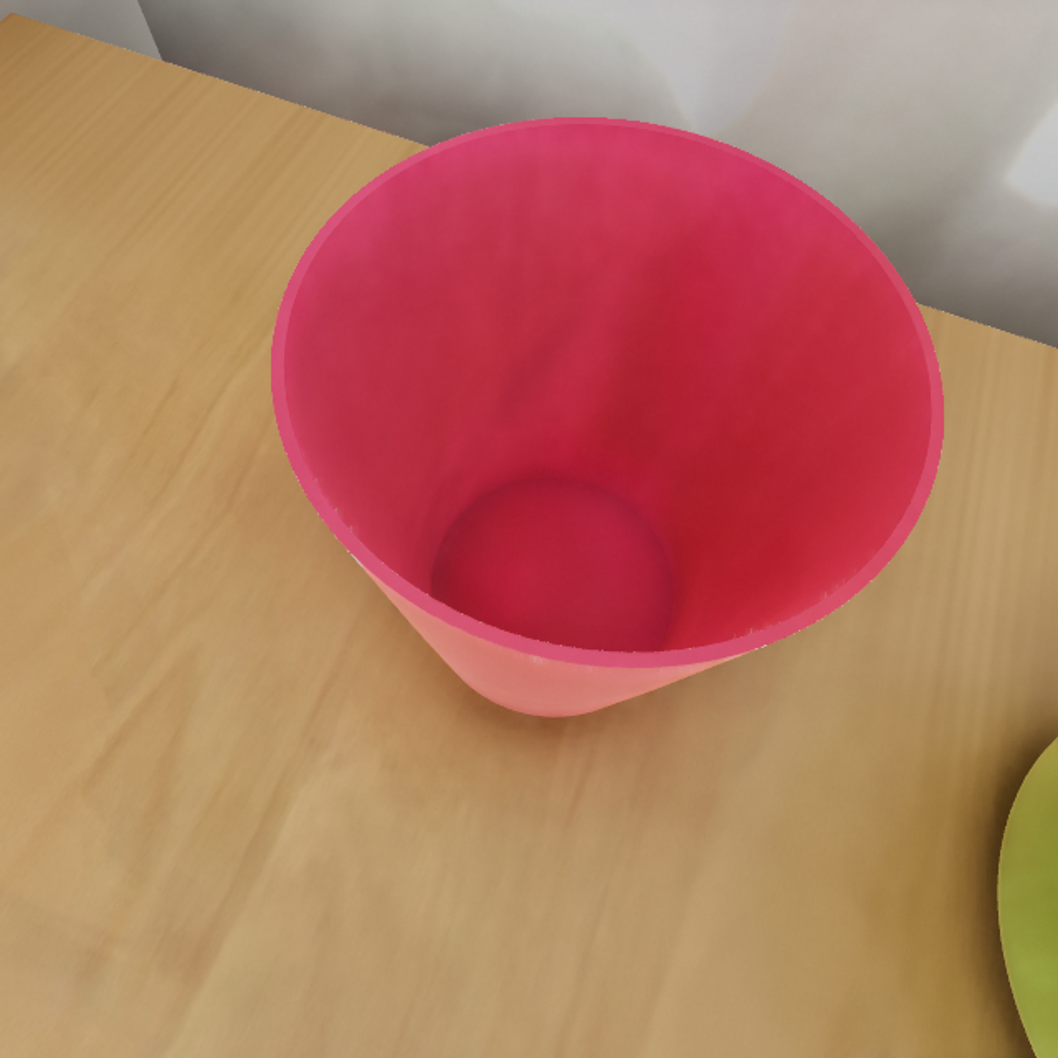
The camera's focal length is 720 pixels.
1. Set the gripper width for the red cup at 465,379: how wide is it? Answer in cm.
Somewhere near 7.7 cm.
